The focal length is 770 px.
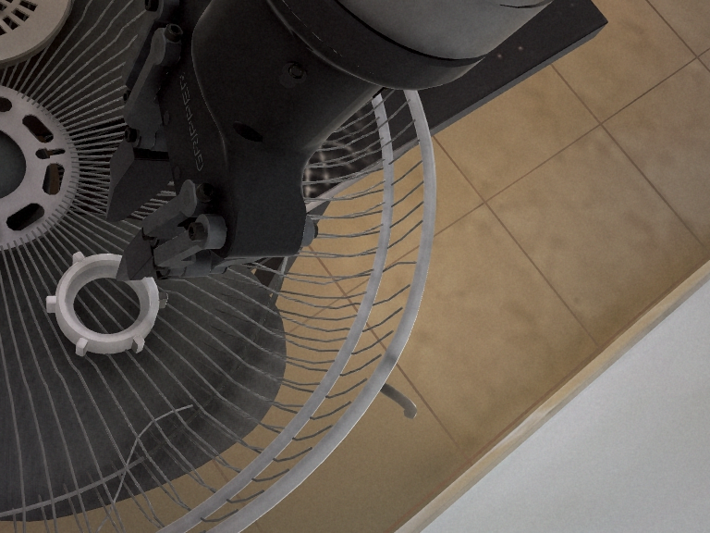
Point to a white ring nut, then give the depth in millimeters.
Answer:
(108, 268), 346 millimeters

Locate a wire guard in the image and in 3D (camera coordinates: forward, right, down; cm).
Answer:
(314, 401), at (33.1, -1.7, 5.8)

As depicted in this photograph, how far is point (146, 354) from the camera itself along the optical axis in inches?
14.10

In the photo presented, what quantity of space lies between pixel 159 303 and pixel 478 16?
23.1 cm

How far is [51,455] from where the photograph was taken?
32.3 centimetres

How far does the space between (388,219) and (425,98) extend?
0.148m

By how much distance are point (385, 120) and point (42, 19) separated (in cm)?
18.3

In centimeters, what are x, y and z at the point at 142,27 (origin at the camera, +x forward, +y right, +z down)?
(24.9, -6.9, -7.8)

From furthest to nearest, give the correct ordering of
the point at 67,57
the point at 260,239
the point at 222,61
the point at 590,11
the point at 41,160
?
the point at 590,11
the point at 67,57
the point at 41,160
the point at 260,239
the point at 222,61

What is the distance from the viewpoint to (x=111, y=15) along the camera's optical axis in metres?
0.417

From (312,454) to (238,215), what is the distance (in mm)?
113

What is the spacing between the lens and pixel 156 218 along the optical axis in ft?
0.804

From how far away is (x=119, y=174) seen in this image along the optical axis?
294mm

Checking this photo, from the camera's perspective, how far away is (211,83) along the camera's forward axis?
0.202m

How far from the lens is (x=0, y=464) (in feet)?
1.033

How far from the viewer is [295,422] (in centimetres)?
32.5

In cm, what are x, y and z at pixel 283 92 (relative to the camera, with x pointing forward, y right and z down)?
(19.2, -1.8, -4.3)

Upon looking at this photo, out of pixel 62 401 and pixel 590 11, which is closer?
pixel 62 401

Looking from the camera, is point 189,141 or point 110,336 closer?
point 189,141
